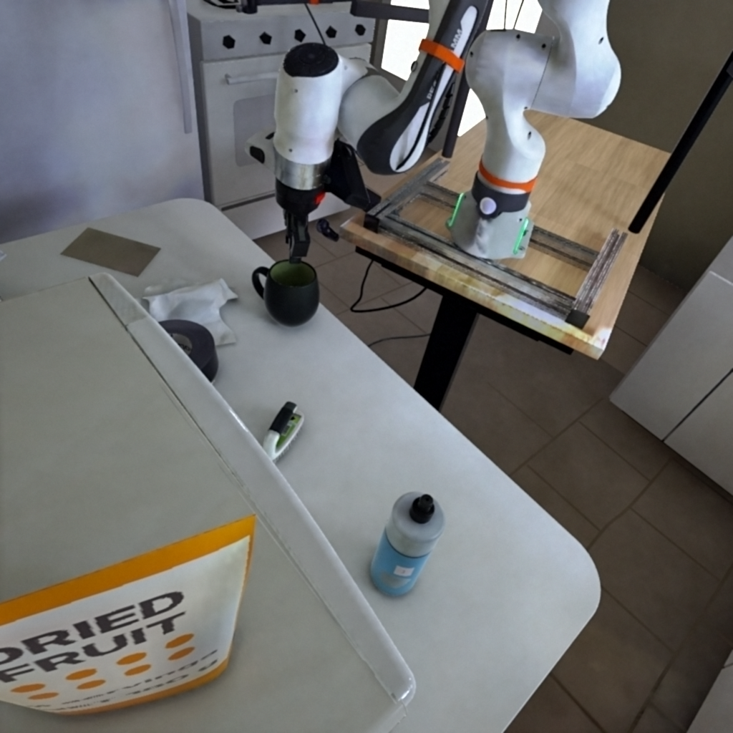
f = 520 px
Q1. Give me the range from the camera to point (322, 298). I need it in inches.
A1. I'd estimate 87.6 inches.

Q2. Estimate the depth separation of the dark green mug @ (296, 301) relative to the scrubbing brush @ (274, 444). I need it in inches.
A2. Something like 6.8 inches.

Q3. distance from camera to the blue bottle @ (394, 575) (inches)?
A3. Looks like 25.2 inches.

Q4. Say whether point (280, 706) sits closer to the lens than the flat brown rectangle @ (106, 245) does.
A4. yes

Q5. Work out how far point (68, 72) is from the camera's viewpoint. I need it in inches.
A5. Close to 57.3 inches.

